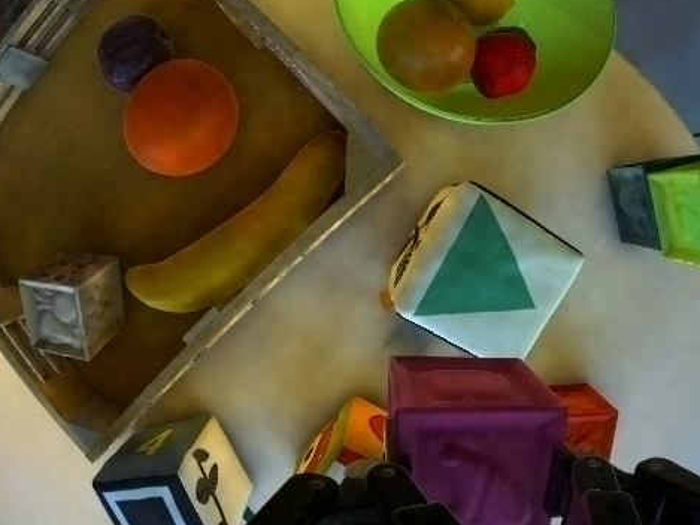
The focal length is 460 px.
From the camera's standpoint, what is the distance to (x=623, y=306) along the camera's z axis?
0.979ft

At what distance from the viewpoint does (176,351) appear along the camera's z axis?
315mm

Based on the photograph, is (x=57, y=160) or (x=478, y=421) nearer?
(x=478, y=421)

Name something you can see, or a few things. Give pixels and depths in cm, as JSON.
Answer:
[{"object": "green triangle cube", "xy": [473, 278], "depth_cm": 21.9}, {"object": "round orange toy", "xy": [178, 131], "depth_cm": 23.6}, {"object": "orange-brown fruit", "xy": [417, 30], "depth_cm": 22.4}, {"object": "gray cube", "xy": [72, 287], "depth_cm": 24.7}]

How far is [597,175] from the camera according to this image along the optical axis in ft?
0.95

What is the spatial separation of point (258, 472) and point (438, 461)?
0.809 feet

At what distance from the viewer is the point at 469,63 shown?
240 mm

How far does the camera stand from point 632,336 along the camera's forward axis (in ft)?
0.99

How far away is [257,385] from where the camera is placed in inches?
12.62

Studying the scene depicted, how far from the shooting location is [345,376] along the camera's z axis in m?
0.32

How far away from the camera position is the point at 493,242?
0.711 ft

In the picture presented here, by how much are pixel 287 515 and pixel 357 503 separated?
22 millimetres

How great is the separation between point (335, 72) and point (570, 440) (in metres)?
0.29

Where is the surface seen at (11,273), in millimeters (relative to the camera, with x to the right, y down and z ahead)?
(-288, 3, 318)

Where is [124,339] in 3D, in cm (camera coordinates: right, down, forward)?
(-17.2, 5.5, 31.7)

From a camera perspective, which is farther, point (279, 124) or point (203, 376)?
point (203, 376)

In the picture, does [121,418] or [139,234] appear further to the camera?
[139,234]

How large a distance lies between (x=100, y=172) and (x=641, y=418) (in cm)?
46.4
